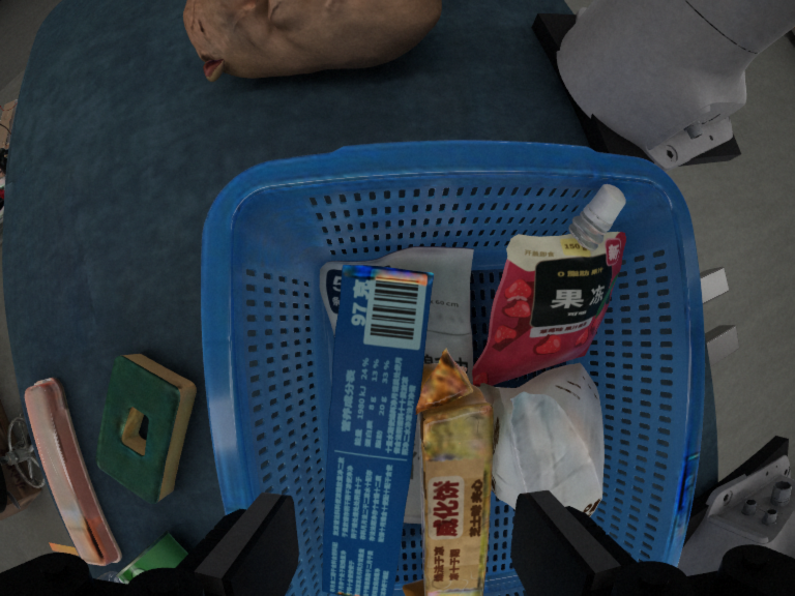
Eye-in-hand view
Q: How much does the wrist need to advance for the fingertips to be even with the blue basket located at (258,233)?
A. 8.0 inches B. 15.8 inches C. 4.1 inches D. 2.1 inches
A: C
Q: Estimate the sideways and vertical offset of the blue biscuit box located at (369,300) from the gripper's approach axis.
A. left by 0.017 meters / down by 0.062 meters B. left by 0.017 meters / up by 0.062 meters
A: B
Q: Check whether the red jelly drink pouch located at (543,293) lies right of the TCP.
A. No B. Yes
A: B
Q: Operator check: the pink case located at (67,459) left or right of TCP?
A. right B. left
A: B
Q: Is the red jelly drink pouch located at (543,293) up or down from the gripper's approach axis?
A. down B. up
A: B
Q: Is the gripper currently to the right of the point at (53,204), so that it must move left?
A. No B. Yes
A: B
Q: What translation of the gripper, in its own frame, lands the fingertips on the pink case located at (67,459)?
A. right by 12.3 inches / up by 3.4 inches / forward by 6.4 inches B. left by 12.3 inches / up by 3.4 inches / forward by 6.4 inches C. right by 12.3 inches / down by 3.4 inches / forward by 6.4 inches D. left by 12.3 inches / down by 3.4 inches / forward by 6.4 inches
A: D
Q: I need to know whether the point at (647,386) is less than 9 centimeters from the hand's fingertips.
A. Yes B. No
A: B
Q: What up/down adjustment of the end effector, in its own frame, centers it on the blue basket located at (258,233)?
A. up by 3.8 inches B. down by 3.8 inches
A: A
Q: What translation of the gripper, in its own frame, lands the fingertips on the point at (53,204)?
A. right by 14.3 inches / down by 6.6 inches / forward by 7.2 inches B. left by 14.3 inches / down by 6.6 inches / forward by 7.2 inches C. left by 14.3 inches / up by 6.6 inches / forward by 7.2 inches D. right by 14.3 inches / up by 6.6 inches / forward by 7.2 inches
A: C
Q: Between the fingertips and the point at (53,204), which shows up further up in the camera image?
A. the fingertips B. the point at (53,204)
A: B
